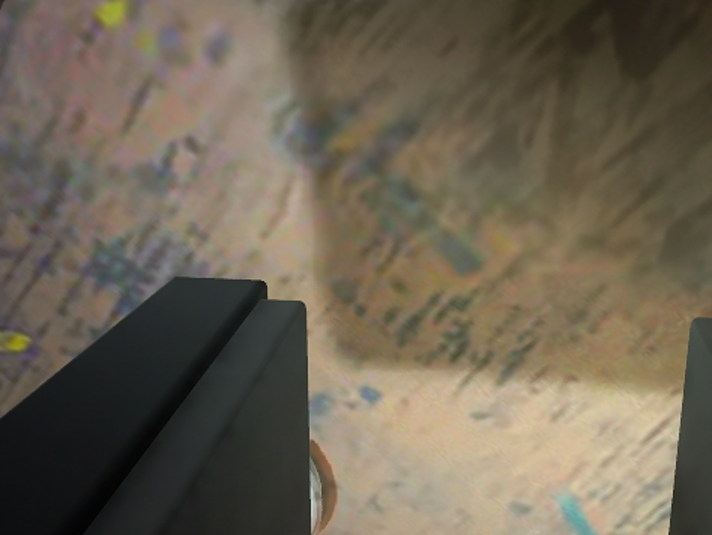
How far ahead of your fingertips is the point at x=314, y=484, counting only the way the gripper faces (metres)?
0.052 m
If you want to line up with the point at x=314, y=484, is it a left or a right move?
Left
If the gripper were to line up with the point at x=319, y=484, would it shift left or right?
Left
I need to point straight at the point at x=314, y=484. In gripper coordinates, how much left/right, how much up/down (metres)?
Left by 0.024 m; down by 0.031 m
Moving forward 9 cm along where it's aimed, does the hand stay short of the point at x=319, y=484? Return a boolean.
False
